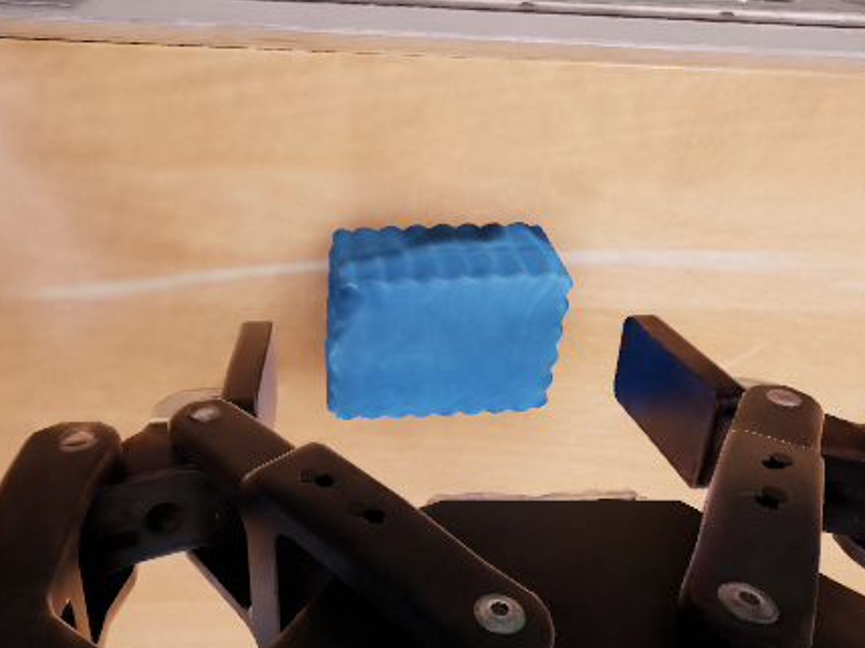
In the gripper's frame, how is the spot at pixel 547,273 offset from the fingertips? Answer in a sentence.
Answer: In the end effector's own frame, reaching the spot at pixel 547,273 takes a move of 2.8 cm right, 1.4 cm up and 0.6 cm forward.
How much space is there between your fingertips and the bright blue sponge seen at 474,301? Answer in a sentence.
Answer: From the fingertips, the distance to the bright blue sponge seen at 474,301 comes to 1.4 cm.
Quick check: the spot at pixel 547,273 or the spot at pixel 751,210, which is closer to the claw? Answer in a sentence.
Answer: Of the spot at pixel 547,273 and the spot at pixel 751,210, the one with less distance to the fingertips is the spot at pixel 547,273.
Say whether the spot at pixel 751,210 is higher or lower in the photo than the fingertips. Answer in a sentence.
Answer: The spot at pixel 751,210 is higher in the photo.
